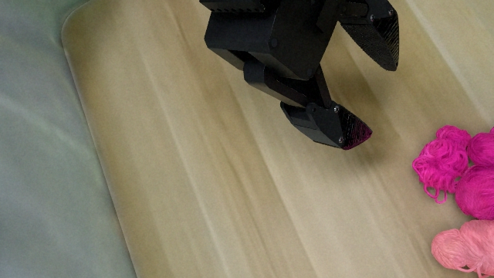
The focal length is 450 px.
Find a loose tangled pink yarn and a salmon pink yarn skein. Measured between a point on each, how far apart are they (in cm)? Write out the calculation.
Loose tangled pink yarn: pixel (445, 147), depth: about 42.5 cm
Salmon pink yarn skein: pixel (454, 254), depth: about 39.1 cm
Difference across the image: about 9.3 cm
Depth difference = 42.5 - 39.1 = 3.4 cm
Distance = sqrt(difference across the image^2 + depth difference^2) = sqrt(9.3^2 + 3.4^2) = 9.9 cm
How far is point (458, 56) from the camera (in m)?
0.47
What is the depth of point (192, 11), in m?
0.57
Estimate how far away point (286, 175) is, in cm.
49.0
